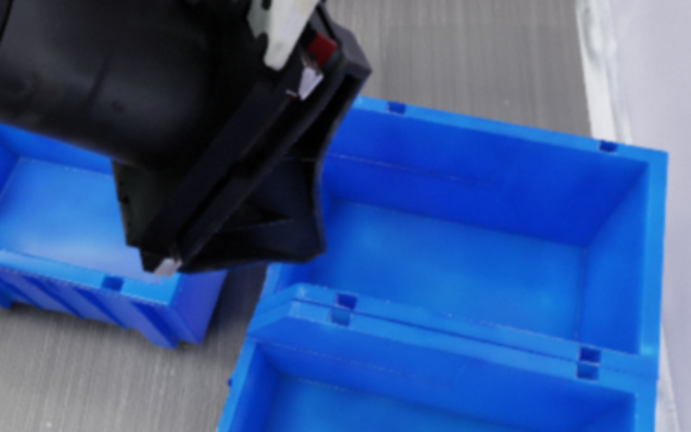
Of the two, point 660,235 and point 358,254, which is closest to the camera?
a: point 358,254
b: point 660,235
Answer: b
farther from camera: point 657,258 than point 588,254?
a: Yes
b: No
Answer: b
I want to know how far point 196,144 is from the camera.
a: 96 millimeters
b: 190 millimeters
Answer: b
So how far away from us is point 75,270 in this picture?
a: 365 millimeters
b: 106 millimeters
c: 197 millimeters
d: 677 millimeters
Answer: a
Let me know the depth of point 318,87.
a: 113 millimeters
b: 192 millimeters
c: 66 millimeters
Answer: b
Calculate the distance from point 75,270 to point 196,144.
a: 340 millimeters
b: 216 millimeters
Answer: b
